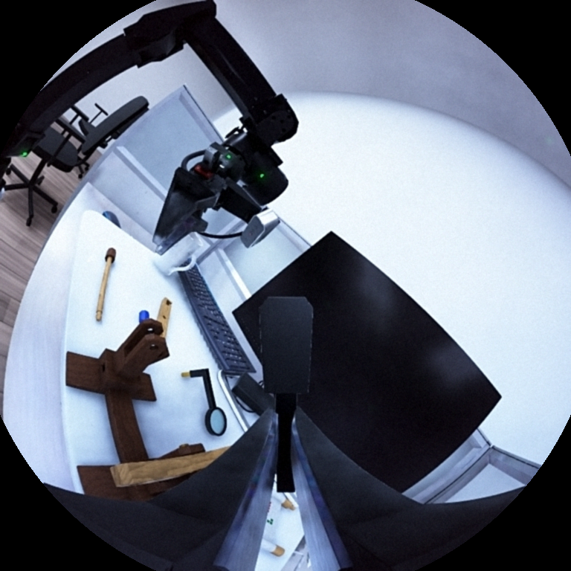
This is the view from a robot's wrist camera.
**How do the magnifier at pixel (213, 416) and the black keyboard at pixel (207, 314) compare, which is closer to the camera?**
The magnifier is closest.

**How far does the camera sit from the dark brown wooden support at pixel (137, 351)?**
Close to 16.0 cm.

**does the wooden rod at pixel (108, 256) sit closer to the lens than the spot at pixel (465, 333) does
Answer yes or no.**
Yes

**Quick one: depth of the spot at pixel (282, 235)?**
I'd say 83.3 cm.

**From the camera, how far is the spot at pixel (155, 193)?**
Depth: 63.0 cm.

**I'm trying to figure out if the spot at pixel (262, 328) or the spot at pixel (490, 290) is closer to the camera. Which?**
Closer: the spot at pixel (262, 328)

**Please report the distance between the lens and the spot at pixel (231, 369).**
41.8 cm or so.

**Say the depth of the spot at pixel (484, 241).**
I'd say 55.2 cm.

